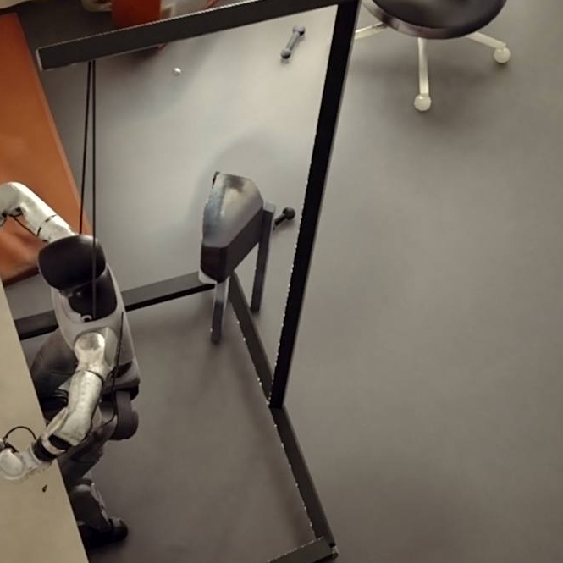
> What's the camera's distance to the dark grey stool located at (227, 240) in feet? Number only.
14.3
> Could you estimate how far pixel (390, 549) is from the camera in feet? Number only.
15.0
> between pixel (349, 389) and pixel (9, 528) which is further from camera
pixel (349, 389)
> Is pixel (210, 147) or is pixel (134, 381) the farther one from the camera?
pixel (210, 147)
